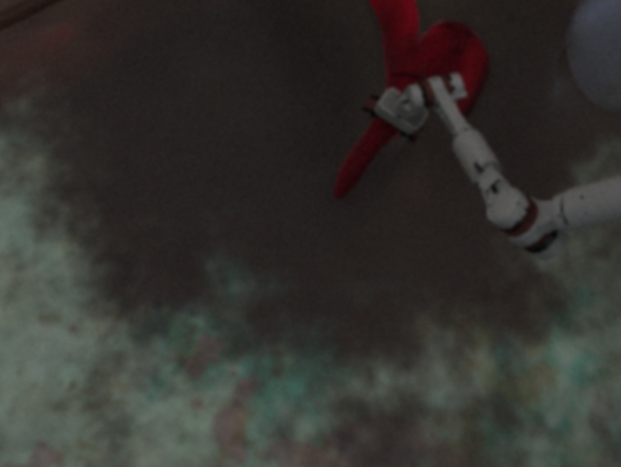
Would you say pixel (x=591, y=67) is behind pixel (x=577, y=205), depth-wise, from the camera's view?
Yep.
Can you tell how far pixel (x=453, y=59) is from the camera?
10.9 ft.
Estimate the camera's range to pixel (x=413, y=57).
10.8 ft.
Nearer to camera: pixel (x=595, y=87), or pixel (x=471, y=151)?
Pixel (x=471, y=151).
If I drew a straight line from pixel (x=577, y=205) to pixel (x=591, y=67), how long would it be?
2.2 ft.
